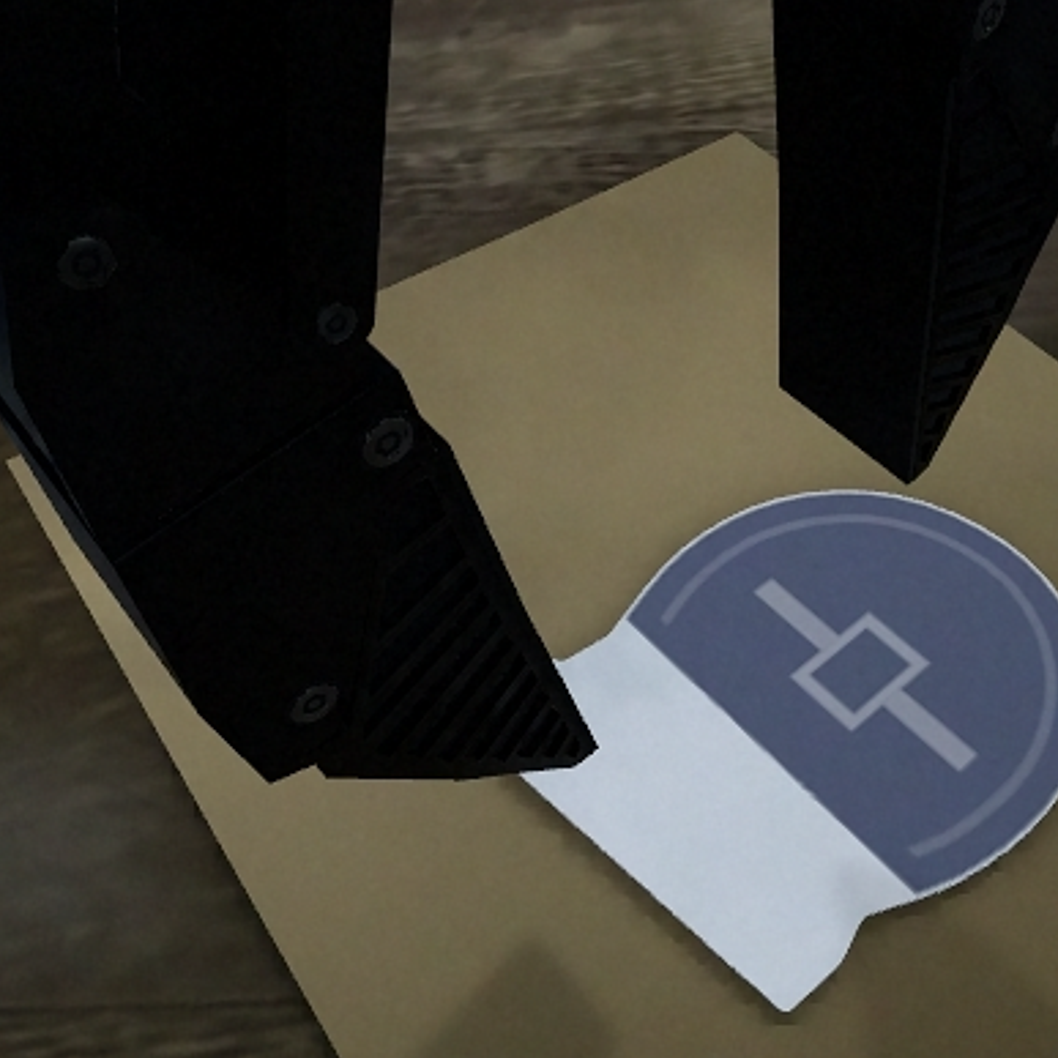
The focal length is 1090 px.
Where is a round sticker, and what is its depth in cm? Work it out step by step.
Location: (895, 764)
Endpoints: (678, 554), (959, 880)
Size in the image = sqrt((959 - 678)**2 + (880 - 554)**2) = 430 px
Real size ~ 10.0 cm
Depth = focal length * real size / size in the image = 1090 * 10.0 / 430 = 25.3 cm
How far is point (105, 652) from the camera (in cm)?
26.1
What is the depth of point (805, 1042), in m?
0.208
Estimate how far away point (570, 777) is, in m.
0.234
